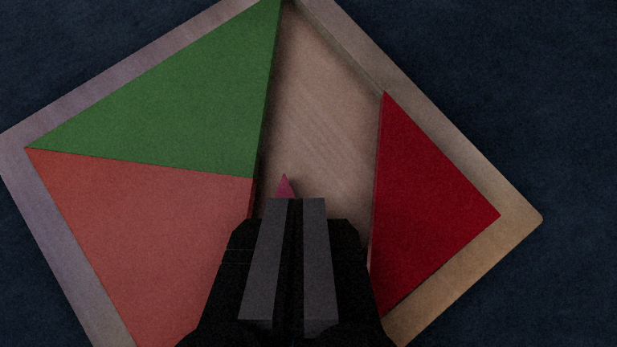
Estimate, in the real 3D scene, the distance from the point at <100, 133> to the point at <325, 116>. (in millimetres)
69

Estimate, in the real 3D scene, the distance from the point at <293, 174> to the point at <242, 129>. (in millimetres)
21

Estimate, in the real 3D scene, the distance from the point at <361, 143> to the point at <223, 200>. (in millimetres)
46

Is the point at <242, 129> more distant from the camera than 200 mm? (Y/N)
N

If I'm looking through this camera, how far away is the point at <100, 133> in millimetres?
100

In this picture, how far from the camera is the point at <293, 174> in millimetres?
104

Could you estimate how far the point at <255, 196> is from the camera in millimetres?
102

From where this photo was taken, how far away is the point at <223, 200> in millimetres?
95

